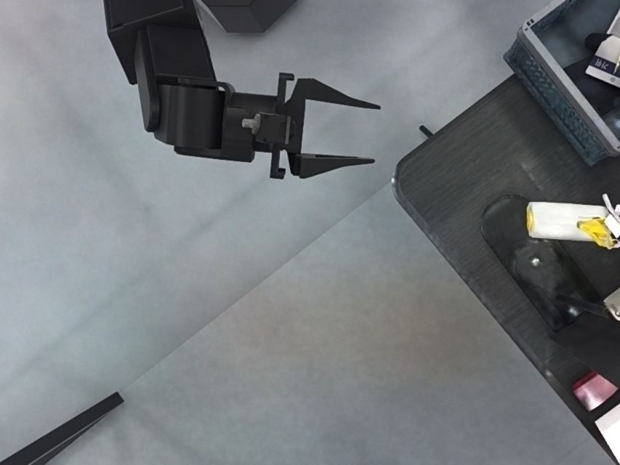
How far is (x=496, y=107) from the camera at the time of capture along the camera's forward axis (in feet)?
3.788

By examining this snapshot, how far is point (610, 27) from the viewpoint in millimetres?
1123

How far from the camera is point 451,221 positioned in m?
1.157

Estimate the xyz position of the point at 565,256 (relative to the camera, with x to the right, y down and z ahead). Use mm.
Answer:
(350, 32, 1137)

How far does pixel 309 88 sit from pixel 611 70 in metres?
0.529

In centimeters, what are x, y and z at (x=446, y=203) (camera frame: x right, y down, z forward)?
(19.2, -4.1, 115.8)

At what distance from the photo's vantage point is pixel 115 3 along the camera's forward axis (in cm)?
96.1

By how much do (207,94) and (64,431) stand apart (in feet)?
3.422

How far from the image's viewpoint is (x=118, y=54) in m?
0.951

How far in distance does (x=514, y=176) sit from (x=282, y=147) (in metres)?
0.477

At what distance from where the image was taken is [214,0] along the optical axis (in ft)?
5.540

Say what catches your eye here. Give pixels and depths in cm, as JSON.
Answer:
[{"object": "yellow handled paint roller", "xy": [538, 224], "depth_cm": 89.6}]

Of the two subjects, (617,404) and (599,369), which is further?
(617,404)

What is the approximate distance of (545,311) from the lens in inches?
44.79

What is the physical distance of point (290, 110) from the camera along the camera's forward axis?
787 mm

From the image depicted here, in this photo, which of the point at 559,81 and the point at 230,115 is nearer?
the point at 230,115

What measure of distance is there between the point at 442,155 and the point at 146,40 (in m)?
0.457

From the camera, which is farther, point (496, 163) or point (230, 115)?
point (496, 163)
